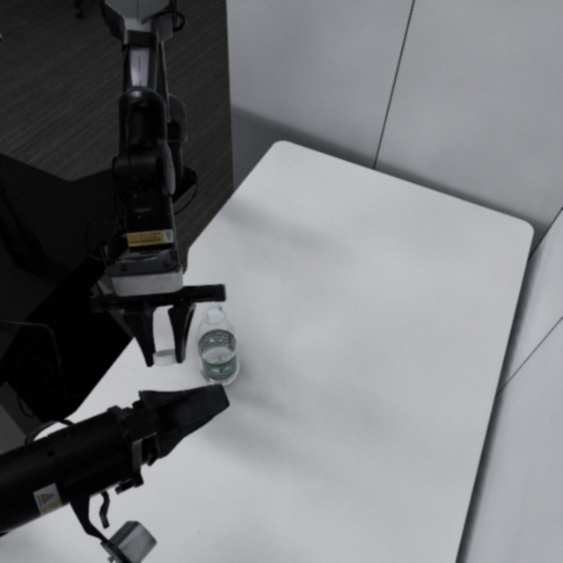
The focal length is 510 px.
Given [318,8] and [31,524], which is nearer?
[31,524]

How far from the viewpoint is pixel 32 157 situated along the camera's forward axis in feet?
7.38

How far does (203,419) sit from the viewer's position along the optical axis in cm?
43.6

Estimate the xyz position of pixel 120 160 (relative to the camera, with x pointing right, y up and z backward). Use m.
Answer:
(-0.185, 0.140, -0.593)

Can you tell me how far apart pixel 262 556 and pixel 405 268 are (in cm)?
56.0

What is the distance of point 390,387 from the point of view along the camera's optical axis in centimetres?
82.8

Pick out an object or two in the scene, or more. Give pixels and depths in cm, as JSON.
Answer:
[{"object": "white bottle cap", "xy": [158, 359], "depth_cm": 62.7}, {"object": "clear water bottle", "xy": [216, 331], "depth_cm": 70.7}]

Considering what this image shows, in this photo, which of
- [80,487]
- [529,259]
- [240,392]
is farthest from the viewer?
[529,259]

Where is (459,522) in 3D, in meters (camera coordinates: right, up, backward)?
(0.245, -0.332, -0.706)

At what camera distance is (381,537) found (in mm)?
690

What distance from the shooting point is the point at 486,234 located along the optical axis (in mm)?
1051

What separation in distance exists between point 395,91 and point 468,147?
189mm

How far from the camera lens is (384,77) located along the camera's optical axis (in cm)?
104.3

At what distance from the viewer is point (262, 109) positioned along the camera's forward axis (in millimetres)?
1261

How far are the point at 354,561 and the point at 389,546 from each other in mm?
51

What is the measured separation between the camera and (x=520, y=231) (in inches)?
41.72

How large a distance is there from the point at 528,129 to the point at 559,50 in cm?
15.1

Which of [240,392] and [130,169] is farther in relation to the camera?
[240,392]
